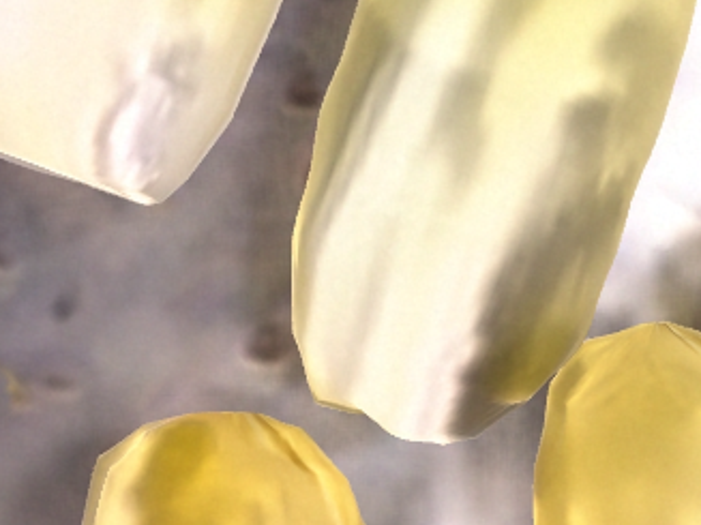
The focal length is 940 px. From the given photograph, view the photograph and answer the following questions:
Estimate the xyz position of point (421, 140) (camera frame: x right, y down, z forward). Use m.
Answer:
(0.010, -0.017, 0.134)

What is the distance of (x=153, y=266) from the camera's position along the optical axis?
170mm

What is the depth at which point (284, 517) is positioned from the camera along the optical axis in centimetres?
13.1

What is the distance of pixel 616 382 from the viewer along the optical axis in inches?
5.82

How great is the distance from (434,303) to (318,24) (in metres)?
0.068

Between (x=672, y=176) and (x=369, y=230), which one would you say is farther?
(x=672, y=176)

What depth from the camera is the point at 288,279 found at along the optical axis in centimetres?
17.4

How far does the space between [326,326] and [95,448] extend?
5.6cm

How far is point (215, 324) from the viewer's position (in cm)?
17.2

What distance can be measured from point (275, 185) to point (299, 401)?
4.0cm

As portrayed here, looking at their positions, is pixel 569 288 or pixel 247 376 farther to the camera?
pixel 247 376

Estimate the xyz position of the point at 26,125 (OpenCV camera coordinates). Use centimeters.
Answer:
(-4.6, -2.0, 13.1)

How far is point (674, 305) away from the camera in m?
0.183

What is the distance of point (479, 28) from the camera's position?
0.135 metres

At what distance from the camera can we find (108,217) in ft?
0.557

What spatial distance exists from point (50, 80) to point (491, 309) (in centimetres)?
7.0
